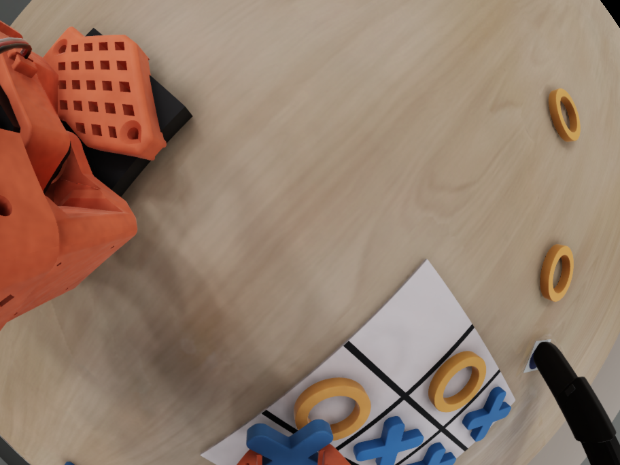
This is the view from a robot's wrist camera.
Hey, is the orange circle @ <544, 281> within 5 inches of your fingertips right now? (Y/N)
N.
